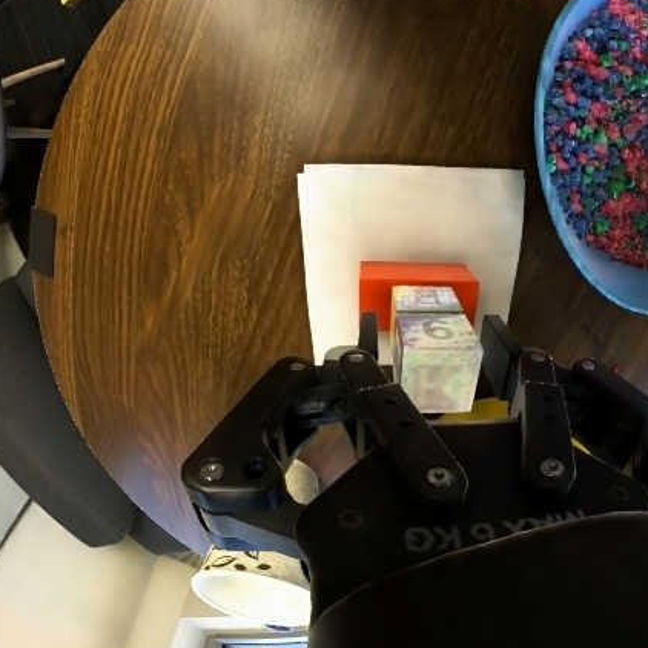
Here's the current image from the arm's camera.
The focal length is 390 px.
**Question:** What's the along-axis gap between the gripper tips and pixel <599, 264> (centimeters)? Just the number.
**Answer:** 0.9

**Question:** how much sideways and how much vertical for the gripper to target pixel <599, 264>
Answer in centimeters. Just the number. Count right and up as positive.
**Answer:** (+8.9, +2.9)

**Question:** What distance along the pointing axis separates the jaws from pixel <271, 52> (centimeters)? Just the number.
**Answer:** 5.7

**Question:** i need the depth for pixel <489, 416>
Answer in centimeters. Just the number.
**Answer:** 20.8

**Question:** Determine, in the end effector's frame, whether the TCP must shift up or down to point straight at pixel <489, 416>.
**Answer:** down

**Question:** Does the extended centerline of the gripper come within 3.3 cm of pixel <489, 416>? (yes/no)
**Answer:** no

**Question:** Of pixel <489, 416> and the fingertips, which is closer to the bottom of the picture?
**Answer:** pixel <489, 416>

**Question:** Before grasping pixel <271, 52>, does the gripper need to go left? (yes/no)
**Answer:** yes

